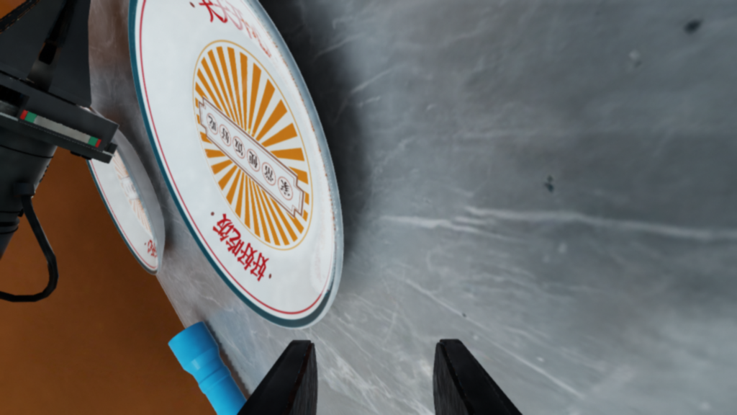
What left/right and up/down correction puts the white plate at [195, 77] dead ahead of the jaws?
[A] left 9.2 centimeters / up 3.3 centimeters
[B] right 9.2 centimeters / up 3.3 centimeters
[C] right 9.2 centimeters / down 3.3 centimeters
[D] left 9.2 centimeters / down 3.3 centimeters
A
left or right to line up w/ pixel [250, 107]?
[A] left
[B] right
A
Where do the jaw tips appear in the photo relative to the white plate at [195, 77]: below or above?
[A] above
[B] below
B
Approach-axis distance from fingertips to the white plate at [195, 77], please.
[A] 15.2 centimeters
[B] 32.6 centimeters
A
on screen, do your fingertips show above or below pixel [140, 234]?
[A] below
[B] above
A
